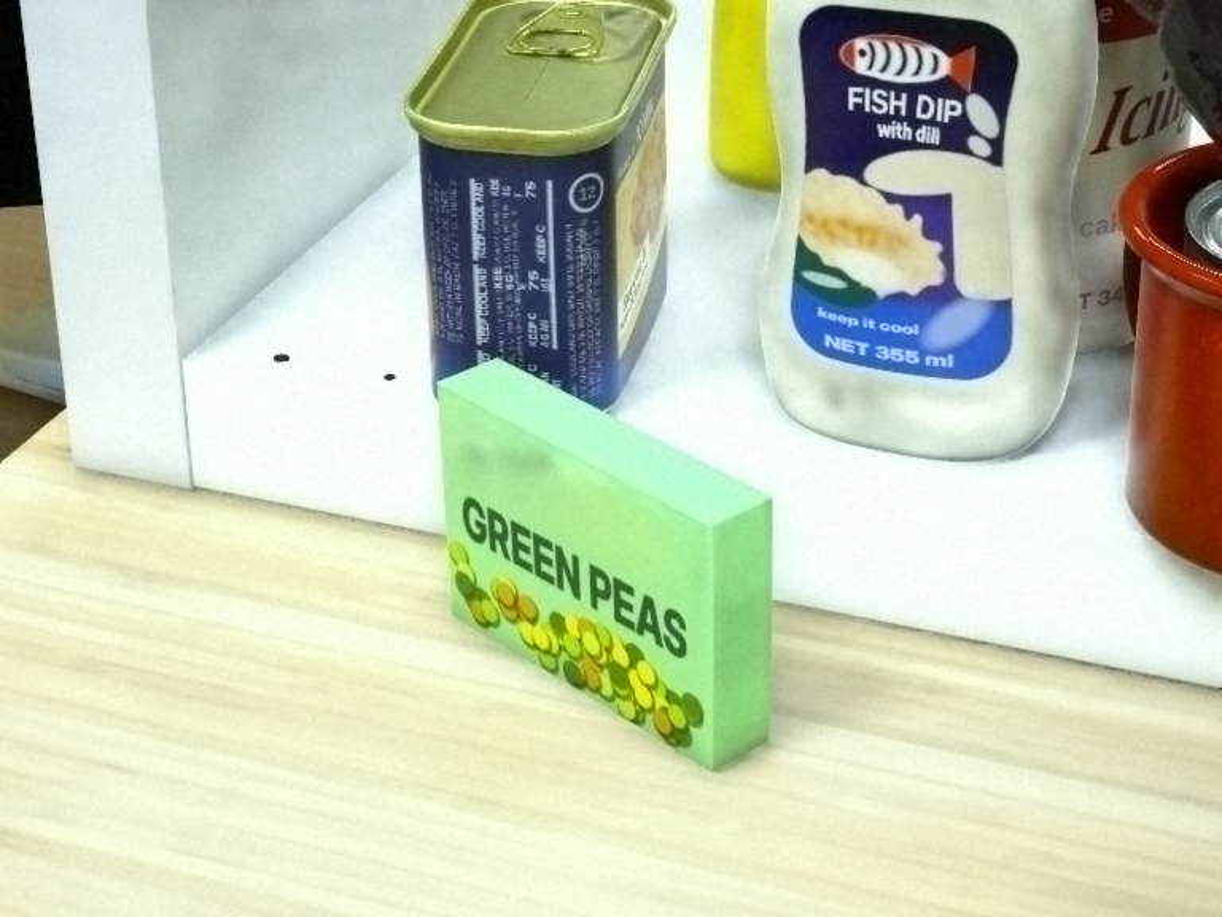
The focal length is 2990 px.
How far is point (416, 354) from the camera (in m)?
0.793
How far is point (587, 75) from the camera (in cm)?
75.3
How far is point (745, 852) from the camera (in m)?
0.665
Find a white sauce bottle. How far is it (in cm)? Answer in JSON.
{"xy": [942, 239], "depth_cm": 71.3}
